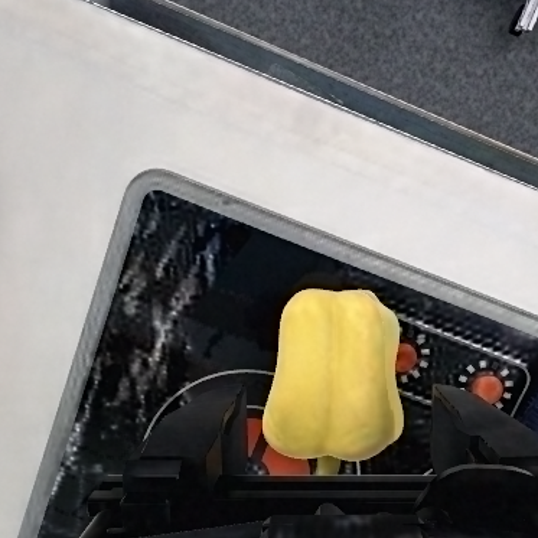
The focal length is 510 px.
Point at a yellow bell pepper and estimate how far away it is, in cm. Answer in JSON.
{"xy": [335, 367], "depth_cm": 16.0}
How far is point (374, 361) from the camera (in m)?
0.160
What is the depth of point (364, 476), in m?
0.106
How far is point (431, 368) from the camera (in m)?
0.201
